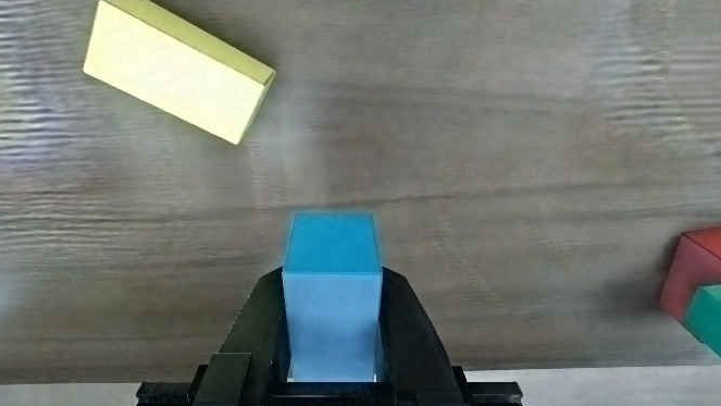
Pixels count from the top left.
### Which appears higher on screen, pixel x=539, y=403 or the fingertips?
The fingertips.

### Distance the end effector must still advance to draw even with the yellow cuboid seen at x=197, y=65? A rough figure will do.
0.03 metres.

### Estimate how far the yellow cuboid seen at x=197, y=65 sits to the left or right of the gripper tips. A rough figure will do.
Left 0.05 metres.

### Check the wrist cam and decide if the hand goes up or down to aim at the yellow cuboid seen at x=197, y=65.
Up.

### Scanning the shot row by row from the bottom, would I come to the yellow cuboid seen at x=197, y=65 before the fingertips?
No.

